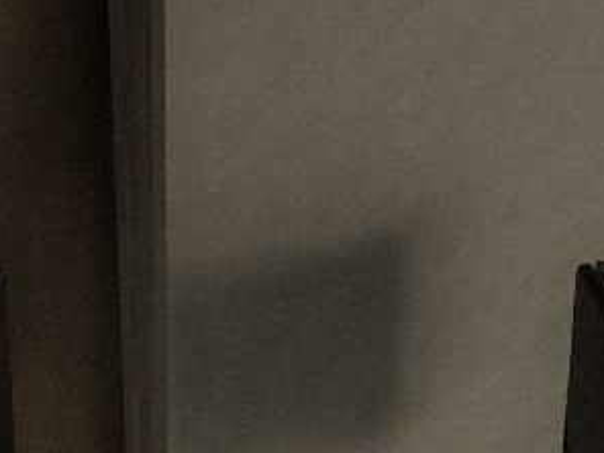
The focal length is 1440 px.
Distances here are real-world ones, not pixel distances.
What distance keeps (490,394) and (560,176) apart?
28 mm

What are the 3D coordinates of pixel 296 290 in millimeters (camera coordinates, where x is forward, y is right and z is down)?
(157, -1, 7)

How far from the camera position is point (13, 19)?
0.511 feet

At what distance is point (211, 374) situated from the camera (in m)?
0.154

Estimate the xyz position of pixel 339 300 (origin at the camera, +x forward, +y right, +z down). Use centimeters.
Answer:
(15.9, 0.4, 0.8)

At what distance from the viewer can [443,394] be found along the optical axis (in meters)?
0.171

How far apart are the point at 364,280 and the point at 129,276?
27 mm

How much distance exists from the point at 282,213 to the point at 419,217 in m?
0.017

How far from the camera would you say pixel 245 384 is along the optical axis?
6.19 inches

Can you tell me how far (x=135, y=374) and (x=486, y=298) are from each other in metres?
0.042

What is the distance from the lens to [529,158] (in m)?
0.167

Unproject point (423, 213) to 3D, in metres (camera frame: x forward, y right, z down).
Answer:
(0.162, 0.014, -0.002)

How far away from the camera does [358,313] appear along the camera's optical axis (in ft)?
0.529

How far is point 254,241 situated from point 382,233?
16mm

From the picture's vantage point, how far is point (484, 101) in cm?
16.1

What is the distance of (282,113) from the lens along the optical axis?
0.491 ft

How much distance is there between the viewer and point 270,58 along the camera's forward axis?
14.7 centimetres
